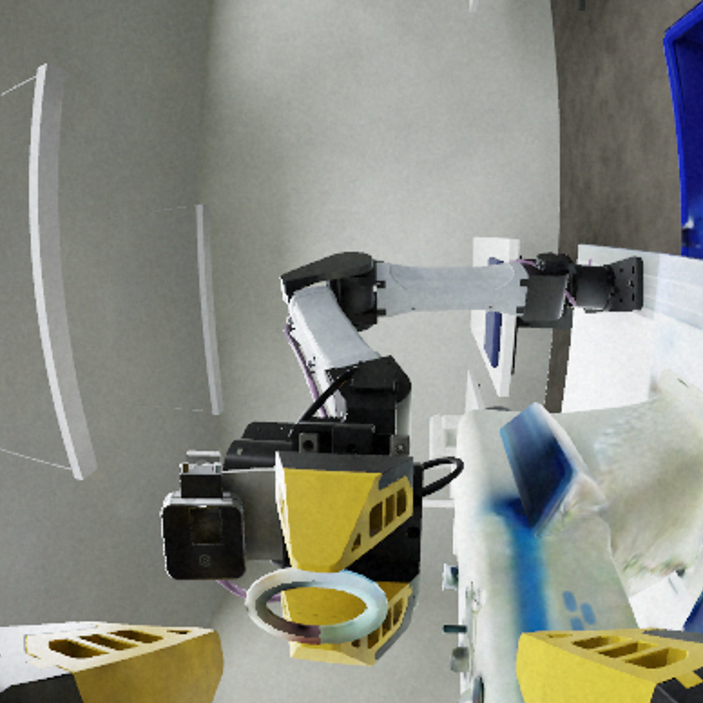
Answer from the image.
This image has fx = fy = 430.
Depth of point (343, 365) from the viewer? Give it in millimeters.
I'd estimate 370 millimeters.
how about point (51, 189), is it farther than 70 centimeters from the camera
yep
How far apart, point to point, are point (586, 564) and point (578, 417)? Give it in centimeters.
Best guess: 22.6 centimeters.
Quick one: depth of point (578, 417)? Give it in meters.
About 0.399 meters.
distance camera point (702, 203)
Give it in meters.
0.564 meters from the camera.
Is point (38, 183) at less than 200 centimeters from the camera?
yep
